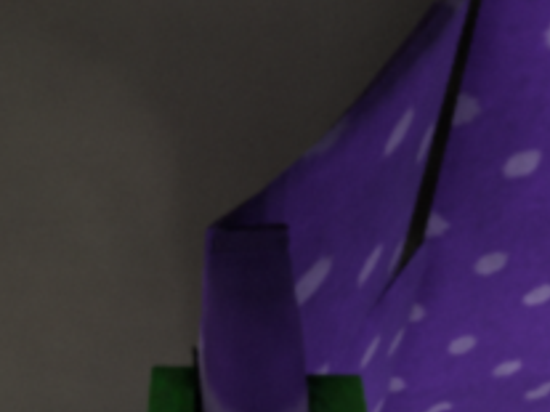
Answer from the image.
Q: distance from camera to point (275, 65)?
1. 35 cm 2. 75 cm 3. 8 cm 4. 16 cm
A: 4
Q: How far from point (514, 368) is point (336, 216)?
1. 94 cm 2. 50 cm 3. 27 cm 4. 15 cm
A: 4
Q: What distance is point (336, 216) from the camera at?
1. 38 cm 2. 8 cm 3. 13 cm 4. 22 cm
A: 3
